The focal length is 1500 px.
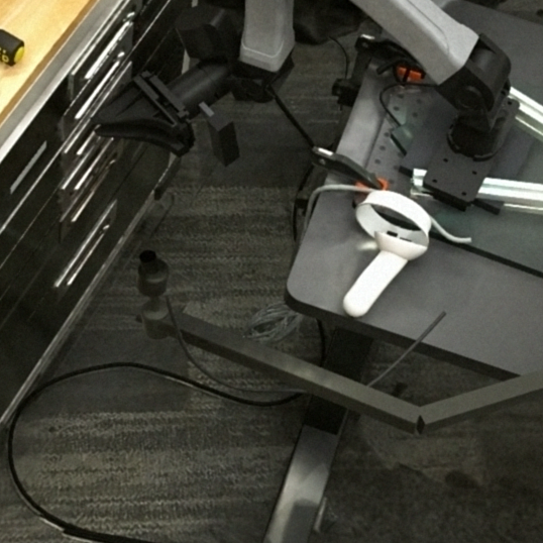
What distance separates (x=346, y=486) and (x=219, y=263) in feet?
1.649

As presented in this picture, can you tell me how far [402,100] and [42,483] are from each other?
91.3 centimetres

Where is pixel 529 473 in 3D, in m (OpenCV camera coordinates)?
(0.449, 0.352, 2.599)

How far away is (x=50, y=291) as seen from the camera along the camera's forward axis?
2267 millimetres

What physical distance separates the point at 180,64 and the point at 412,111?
1.782 ft

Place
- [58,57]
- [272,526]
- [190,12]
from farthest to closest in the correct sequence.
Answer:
[272,526] → [190,12] → [58,57]

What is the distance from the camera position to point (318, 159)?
1904 mm

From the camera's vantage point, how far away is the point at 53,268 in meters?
2.222

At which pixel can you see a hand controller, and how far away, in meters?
[369, 282], 1.796 meters

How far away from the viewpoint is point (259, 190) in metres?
2.894

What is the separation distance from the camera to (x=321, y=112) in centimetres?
303.7

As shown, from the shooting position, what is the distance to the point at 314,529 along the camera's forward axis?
247.7 cm

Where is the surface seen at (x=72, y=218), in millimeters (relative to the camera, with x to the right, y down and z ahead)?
(-293, -78, 2208)

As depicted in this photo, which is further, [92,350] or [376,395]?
[92,350]

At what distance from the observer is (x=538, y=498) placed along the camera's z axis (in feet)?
8.439

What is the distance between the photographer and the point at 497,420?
2655 millimetres

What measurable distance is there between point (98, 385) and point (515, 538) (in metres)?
0.758

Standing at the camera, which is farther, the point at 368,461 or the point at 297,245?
the point at 368,461
